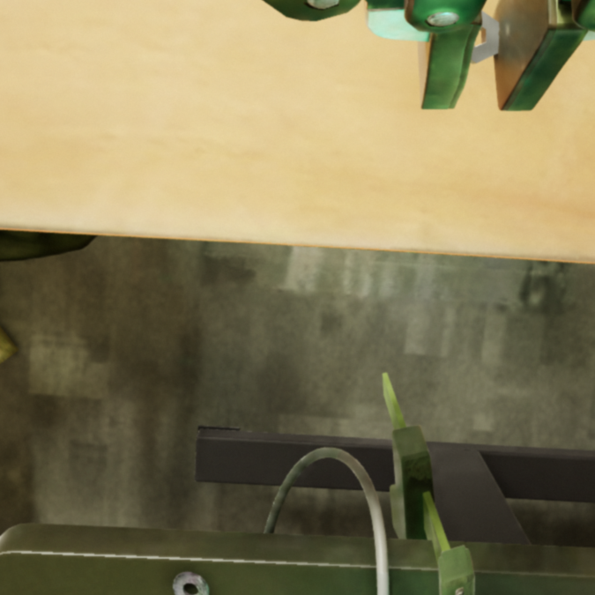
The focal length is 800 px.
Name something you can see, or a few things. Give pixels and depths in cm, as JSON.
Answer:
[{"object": "washer", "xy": [183, 578], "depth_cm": 33.5}]

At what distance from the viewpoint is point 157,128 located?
0.731 ft

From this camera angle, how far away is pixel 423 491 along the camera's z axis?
37.8 cm

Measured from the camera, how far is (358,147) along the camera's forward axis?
22.3 centimetres

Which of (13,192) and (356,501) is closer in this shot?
(13,192)

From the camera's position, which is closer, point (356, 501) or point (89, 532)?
point (89, 532)

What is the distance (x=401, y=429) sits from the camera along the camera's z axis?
0.418 metres

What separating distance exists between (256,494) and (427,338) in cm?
32.4

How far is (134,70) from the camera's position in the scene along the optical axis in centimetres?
22.0

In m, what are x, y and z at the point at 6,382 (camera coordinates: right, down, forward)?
(-0.396, 0.114, 1.123)

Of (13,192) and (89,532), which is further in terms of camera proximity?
(89,532)

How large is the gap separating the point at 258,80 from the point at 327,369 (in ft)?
2.982

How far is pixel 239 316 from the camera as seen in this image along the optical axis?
110.1 cm

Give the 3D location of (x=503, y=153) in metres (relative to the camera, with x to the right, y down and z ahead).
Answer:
(0.058, -0.040, 0.223)

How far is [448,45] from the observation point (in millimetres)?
134

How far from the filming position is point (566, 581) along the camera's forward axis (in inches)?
13.24

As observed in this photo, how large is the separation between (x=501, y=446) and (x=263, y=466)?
30.4 cm

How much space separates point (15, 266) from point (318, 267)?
1.336 ft
